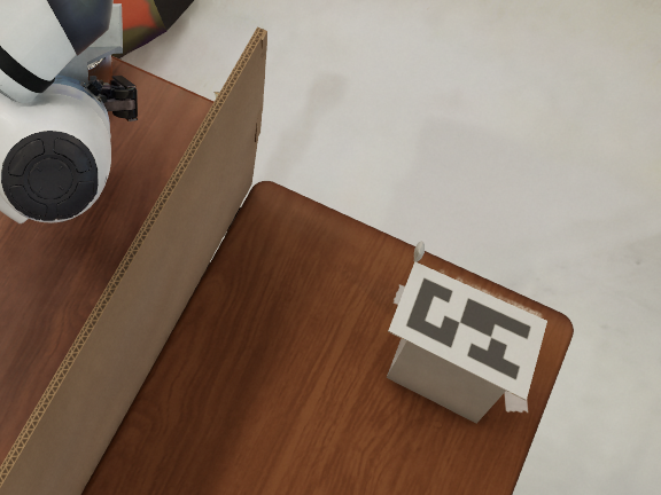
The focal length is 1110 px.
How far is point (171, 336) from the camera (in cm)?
121.4
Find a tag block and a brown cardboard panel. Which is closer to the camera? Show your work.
Tag block: pixel (482, 360), depth ≈ 109.1 cm
Brown cardboard panel: pixel (43, 466), depth ≈ 93.1 cm
Depths: 93.1 < 109.1
Closer: brown cardboard panel
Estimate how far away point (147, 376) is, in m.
1.196
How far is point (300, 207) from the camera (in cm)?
128.7
